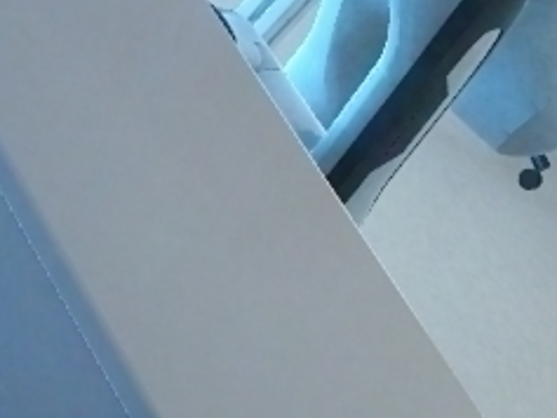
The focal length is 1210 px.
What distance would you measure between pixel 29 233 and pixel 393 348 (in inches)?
5.59

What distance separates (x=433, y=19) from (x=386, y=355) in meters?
0.239

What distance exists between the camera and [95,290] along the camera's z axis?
36.2 centimetres

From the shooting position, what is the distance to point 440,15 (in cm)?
61.2

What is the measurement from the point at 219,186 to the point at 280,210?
2.7cm

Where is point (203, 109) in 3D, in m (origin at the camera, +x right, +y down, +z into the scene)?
(-0.028, -0.037, 0.446)

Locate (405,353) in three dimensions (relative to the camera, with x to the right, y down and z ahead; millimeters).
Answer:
(45, 52, 438)

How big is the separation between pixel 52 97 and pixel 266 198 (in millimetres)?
88

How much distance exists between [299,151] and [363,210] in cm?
24.2

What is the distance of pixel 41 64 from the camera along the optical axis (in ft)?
1.327

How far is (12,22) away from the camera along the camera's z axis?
40.8cm

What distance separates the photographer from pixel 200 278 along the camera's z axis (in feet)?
1.292

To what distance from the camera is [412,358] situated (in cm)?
43.9

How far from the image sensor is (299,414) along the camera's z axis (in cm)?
38.7

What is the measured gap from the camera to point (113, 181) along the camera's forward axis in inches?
15.51

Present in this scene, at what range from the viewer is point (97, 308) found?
35.9 cm

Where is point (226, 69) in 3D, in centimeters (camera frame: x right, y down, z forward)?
(-2.0, -5.5, 47.0)
